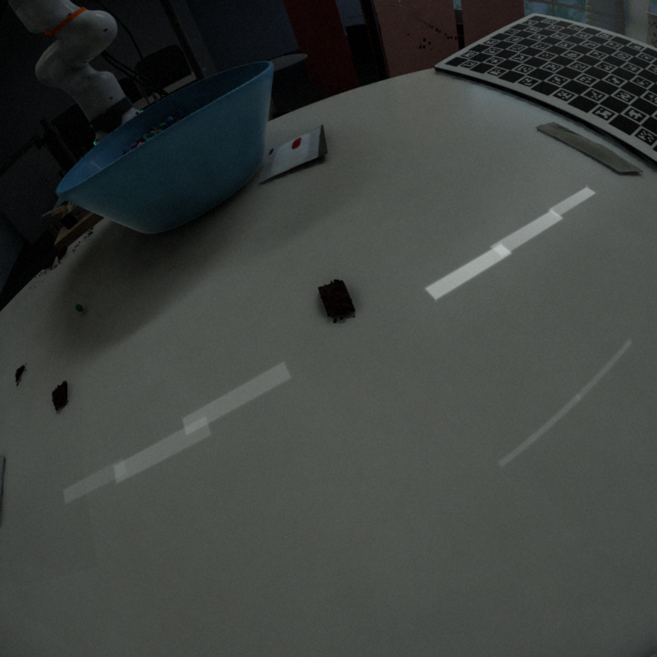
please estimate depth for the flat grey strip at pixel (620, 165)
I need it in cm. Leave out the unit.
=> 13.1
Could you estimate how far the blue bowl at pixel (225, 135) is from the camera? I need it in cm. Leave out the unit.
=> 15.4
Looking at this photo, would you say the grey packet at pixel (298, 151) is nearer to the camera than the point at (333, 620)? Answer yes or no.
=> no
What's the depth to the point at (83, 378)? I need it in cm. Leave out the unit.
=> 14.3
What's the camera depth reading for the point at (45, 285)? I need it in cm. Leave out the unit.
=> 22.9
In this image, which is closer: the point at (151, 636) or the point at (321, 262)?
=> point at (151, 636)
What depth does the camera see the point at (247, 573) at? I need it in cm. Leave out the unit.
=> 7.8
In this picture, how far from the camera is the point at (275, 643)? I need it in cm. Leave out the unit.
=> 6.4
